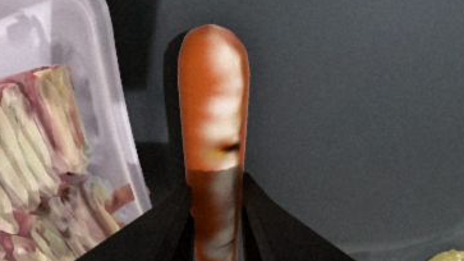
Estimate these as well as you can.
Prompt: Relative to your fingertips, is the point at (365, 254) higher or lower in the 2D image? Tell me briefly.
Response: The point at (365, 254) is lower in the 2D image.

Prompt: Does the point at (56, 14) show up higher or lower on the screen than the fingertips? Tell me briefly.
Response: In the photo, the point at (56, 14) appears higher than the fingertips.

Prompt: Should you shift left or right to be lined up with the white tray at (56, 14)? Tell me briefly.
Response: I'm going with left.

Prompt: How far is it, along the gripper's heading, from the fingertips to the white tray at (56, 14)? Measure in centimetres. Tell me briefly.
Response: 1.0 cm more.

